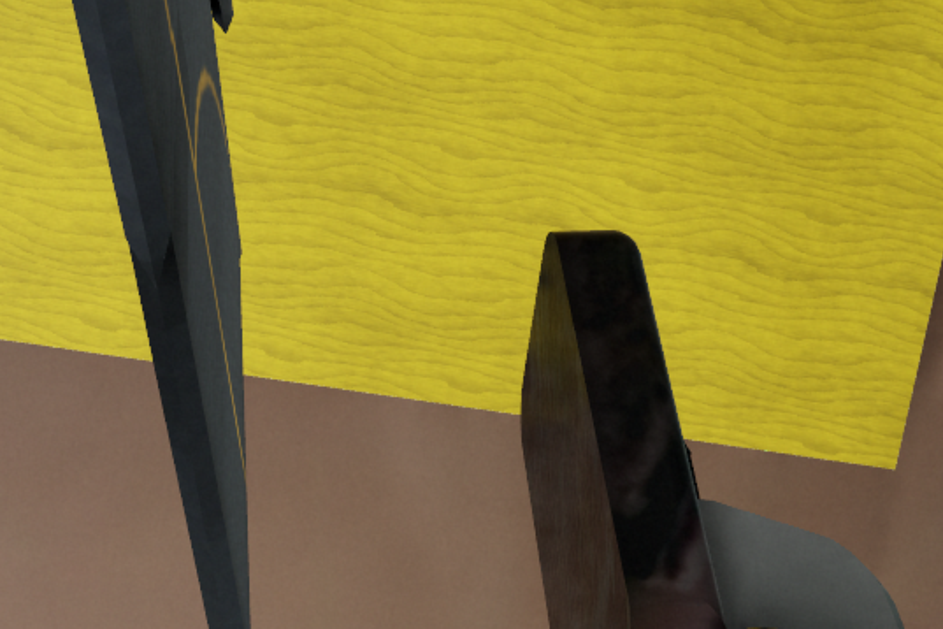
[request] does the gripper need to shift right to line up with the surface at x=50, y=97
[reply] no
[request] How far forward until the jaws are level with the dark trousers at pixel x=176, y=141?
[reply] about 2.9 centimetres
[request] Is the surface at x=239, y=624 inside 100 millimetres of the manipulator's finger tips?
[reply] yes
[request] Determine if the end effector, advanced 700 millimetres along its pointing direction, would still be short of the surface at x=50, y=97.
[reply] no
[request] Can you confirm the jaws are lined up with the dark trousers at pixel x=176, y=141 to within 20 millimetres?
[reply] yes
